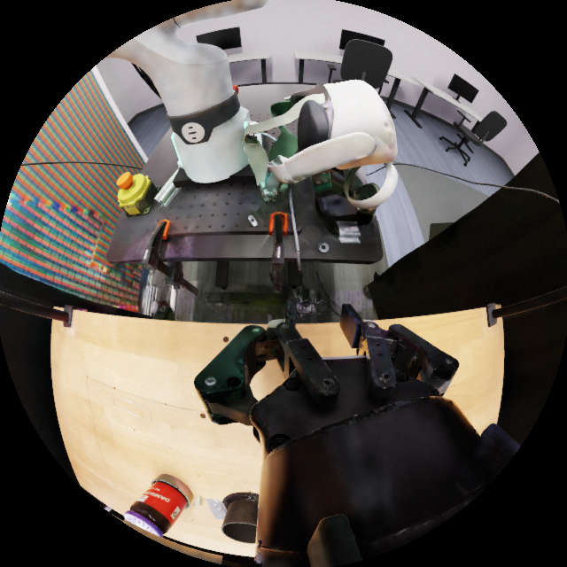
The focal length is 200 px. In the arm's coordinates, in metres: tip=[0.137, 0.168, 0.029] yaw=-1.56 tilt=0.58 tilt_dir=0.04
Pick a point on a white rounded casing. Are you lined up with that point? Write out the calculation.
White rounded casing: pixel (327, 114)
Going straight down, the gripper lands at: (303, 323)
Gap right in the image ≈ 0.015 m
Gap up in the image ≈ 0.197 m
Image right, in the arm's axes = (cos(yaw), sin(yaw)) = (cos(-1.56), sin(-1.56)) = (0.011, -1.000)
Image up, in the arm's axes = (-sin(yaw), cos(yaw)) = (1.000, 0.011)
Move = gap right · image right + gap up · image up = 0.015 · (0.011, -1.000) + 0.197 · (1.000, 0.011) = (0.197, -0.013) m
Target = tip + move = (0.137, 0.168) + (0.197, -0.013) = (0.334, 0.155) m
Distance to move = √(0.197² + (-0.013)²) = 0.197 m
Lined up (within 0.02 m)? 0.197 ≥ 0.02, so no
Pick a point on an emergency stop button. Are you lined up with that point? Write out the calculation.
Emergency stop button: pixel (139, 204)
Going straight down, the gripper lands at: (303, 323)
Gap right in the image ≈ -0.351 m
Gap up in the image ≈ 0.232 m
Image right, in the arm's axes = (cos(yaw), sin(yaw)) = (cos(-1.56), sin(-1.56)) = (0.011, -1.000)
Image up, in the arm's axes = (-sin(yaw), cos(yaw)) = (1.000, 0.011)
Move = gap right · image right + gap up · image up = -0.351 · (0.011, -1.000) + 0.232 · (1.000, 0.011) = (0.228, 0.354) m
Target = tip + move = (0.137, 0.168) + (0.228, 0.354) = (0.365, 0.522) m
Distance to move = √(0.228² + 0.354²) = 0.421 m
Lined up (within 0.02 m)? 0.421 ≥ 0.02, so no
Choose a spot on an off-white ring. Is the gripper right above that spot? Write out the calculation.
Off-white ring: pixel (362, 196)
Going straight down, the gripper lands at: (303, 323)
Gap right in the image ≈ 0.097 m
Gap up in the image ≈ 0.194 m
Image right, in the arm's axes = (cos(yaw), sin(yaw)) = (cos(-1.56), sin(-1.56)) = (0.011, -1.000)
Image up, in the arm's axes = (-sin(yaw), cos(yaw)) = (1.000, 0.011)
Move = gap right · image right + gap up · image up = 0.097 · (0.011, -1.000) + 0.194 · (1.000, 0.011) = (0.195, -0.095) m
Target = tip + move = (0.137, 0.168) + (0.195, -0.095) = (0.332, 0.073) m
Distance to move = √(0.195² + (-0.095)²) = 0.217 m
Lined up (within 0.02 m)? 0.217 ≥ 0.02, so no
